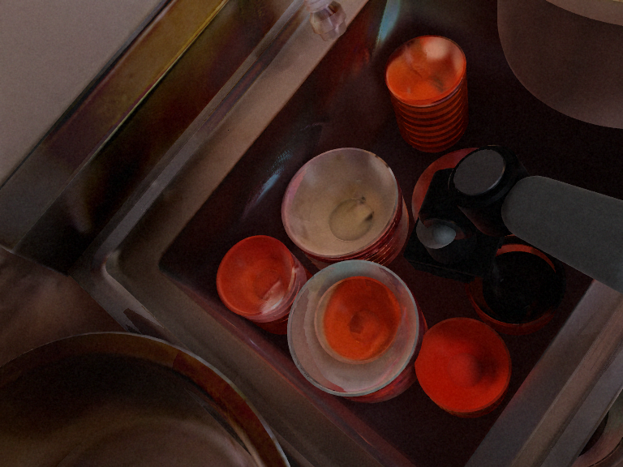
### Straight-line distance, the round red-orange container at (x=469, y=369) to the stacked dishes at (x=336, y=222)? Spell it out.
two hundred seventy-five millimetres

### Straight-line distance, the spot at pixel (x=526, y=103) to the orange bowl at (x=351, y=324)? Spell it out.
four hundred ten millimetres

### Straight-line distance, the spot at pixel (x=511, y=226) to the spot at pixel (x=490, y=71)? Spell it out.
four hundred thirty-two millimetres

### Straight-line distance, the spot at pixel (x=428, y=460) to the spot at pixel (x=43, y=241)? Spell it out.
five hundred sixty-four millimetres

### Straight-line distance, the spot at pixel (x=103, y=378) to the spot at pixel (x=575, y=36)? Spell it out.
five hundred ninety-one millimetres

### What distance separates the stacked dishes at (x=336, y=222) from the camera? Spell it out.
eight hundred twenty-three millimetres

